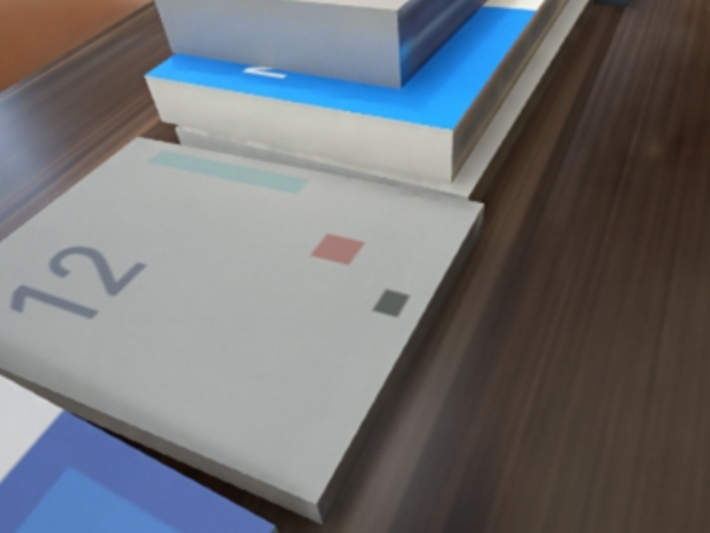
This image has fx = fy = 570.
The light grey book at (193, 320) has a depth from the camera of 23.3cm.
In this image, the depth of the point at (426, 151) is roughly 27.0cm.
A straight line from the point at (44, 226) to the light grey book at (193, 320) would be 11.7cm long.
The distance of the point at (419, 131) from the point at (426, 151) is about 1.1cm.
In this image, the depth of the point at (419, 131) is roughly 26.4cm.
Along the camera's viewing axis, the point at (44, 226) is 28.9cm out.
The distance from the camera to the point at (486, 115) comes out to 29.9cm.
